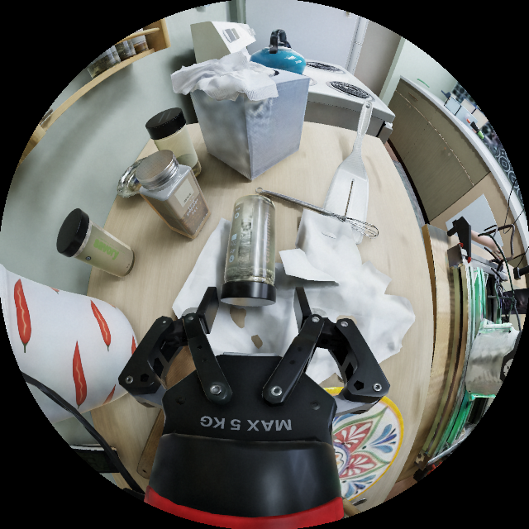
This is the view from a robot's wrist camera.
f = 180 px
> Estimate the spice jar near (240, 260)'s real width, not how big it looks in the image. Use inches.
1.7
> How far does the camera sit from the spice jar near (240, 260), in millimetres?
153
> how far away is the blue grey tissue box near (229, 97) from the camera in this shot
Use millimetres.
120
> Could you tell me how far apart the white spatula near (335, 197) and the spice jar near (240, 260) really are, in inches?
6.6
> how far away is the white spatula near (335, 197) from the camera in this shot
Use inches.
9.1
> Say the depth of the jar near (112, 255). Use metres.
0.162
